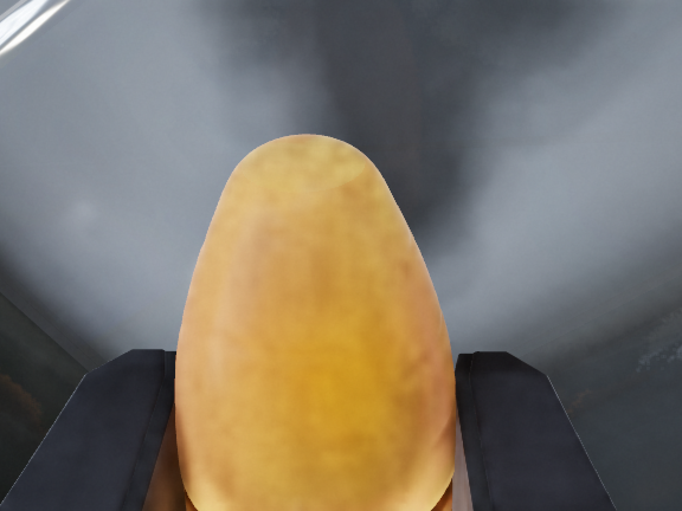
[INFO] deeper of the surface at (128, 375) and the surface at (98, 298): the surface at (98, 298)
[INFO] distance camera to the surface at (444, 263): 6 inches
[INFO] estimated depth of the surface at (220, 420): 4 inches
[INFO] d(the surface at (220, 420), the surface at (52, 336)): 4 inches
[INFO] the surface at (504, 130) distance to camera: 6 inches
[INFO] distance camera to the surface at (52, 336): 7 inches
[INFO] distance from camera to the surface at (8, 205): 6 inches
